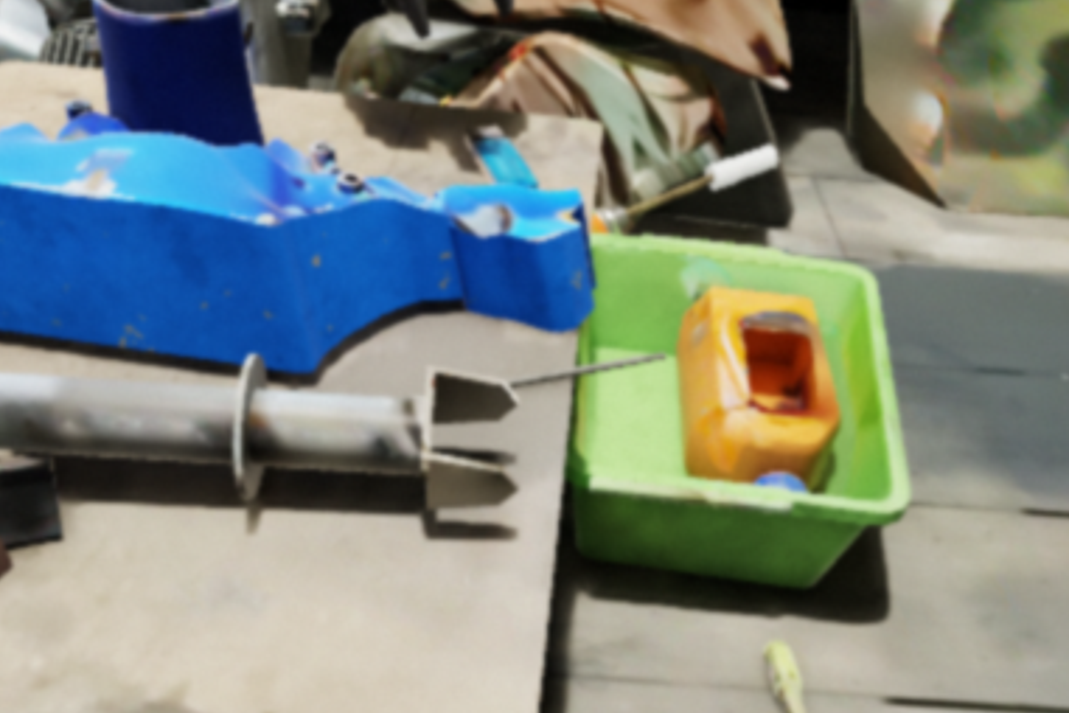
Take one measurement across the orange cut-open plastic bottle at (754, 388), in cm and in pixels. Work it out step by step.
True span ≈ 11.4 cm
Opposite edges: (679, 381), (835, 397)
Apparent span = √((835 − 679)² + (397 − 381)²) = 157 px
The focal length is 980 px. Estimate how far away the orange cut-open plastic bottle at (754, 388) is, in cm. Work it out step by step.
Depth = focal length × true span / apparent span = 980 × 11.4 / 157 = 71.2 cm
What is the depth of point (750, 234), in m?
1.000
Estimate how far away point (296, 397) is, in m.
0.376
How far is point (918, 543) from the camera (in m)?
0.700
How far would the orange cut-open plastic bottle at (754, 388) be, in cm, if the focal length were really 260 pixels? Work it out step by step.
Depth = focal length × true span / apparent span = 260 × 11.4 / 157 = 18.9 cm
